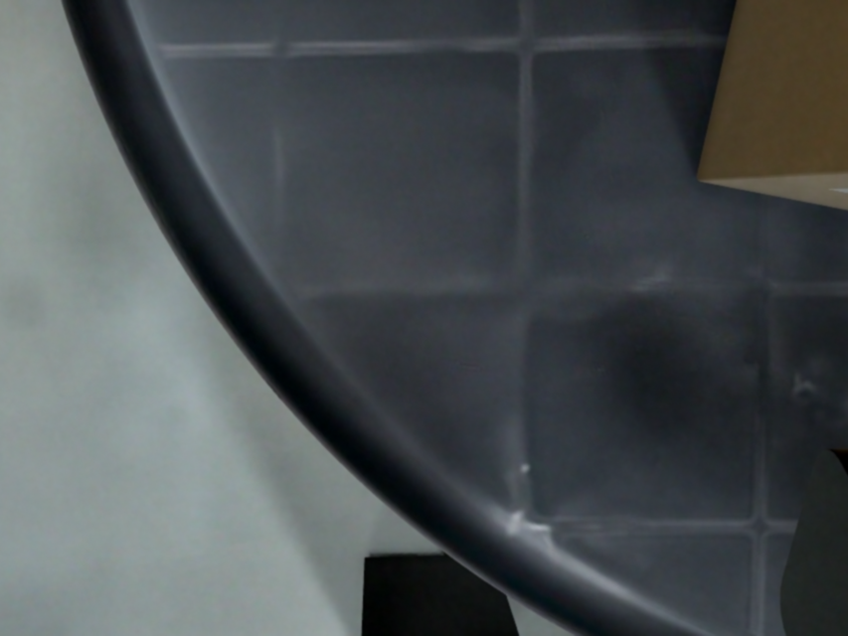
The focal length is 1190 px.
If you compare point x=428, y=36 and point x=809, y=30, the one nearest the gripper jaws is point x=809, y=30.
With respect to the gripper tips, the lateral displacement of point x=361, y=10 is one centimetre right.
Judging by eye, point x=361, y=10 is forty-nine centimetres from the camera.
